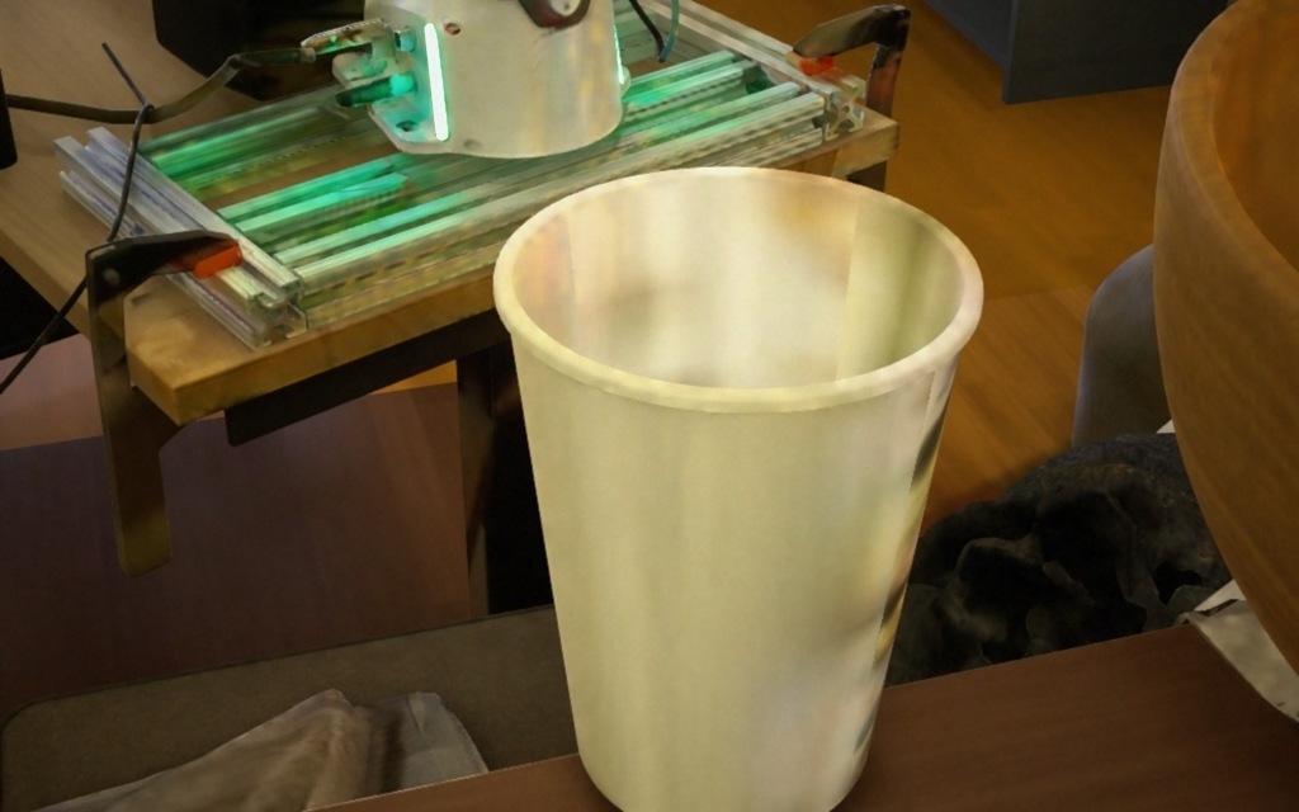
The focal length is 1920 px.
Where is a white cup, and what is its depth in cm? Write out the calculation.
Location: (798, 454)
Opposite edges: (536, 489), (928, 489)
Size in pixels = 928 − 536 = 392 px
Real size ≈ 7.0 cm
Distance = focal length × real size / size in pixels = 1920 × 7.0 / 392 = 34.3 cm
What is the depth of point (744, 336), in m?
0.391
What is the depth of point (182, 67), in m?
1.508
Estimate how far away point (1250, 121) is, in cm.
39.5
